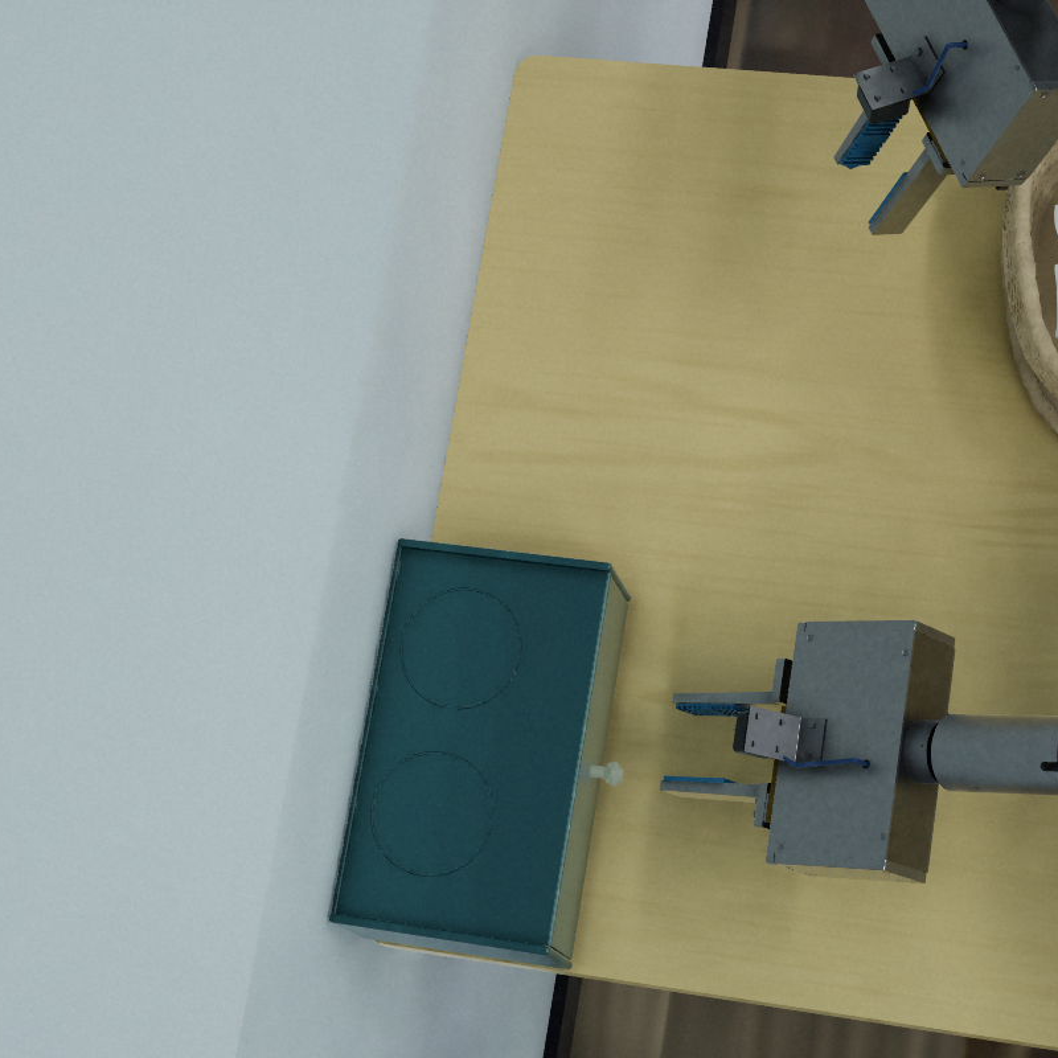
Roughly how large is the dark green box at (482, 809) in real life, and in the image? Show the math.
True size ≈ 25.1 cm
Opposite edges: (457, 952), (529, 552)
Apparent size = √((529 - 457)² + (952 - 552)²) = 406 px
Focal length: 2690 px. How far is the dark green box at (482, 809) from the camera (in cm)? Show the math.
Distance = focal length × true size / apparent size = 2690 × 25.1 / 406 = 166.3 cm
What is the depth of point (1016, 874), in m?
1.65
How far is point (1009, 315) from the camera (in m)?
1.74
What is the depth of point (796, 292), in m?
1.77
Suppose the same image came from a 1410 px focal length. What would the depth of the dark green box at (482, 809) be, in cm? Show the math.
Distance = focal length × true size / apparent size = 1410 × 25.1 / 406 = 87.2 cm
